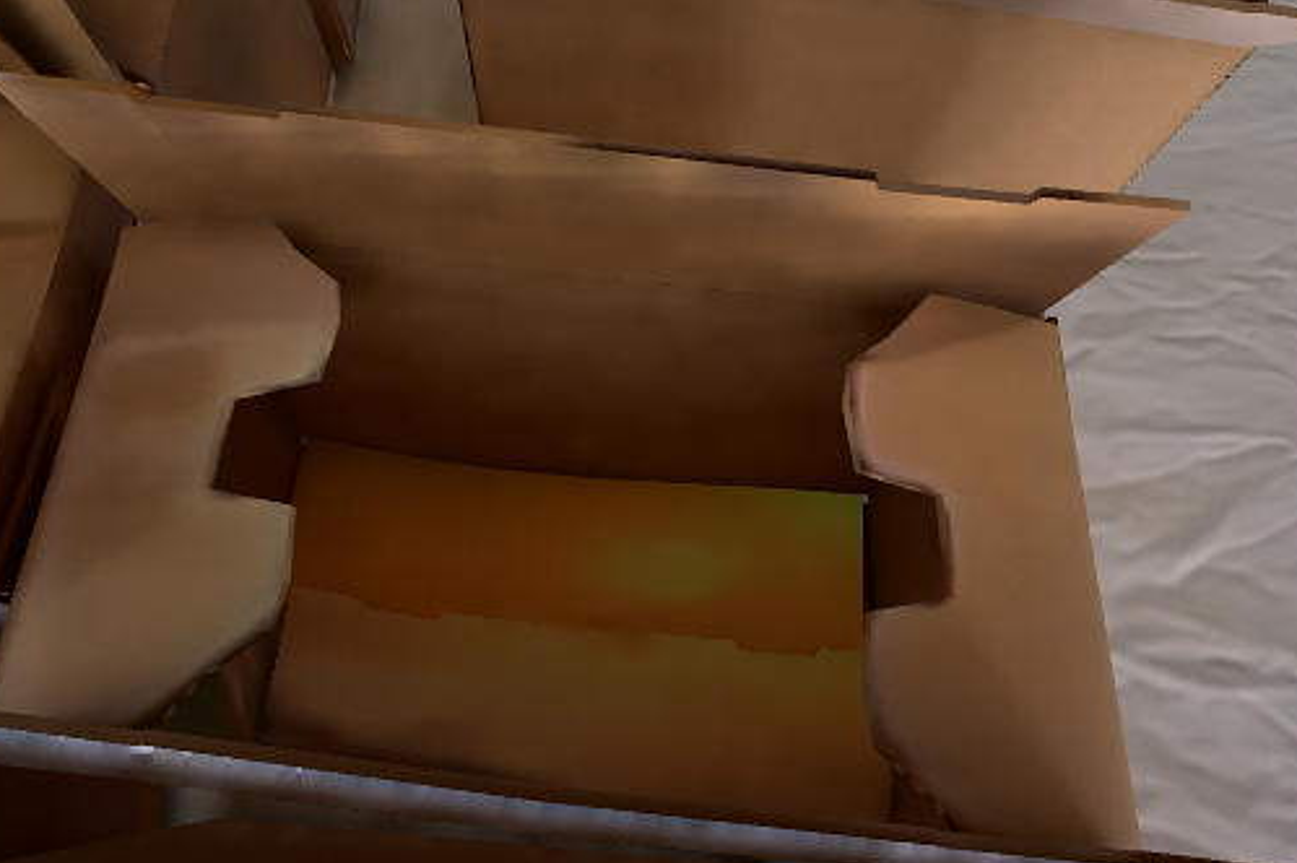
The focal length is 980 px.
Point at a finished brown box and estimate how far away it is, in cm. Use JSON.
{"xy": [474, 601], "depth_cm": 30.4}
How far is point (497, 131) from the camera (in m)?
0.15
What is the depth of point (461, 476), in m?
0.32
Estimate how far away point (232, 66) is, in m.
0.27
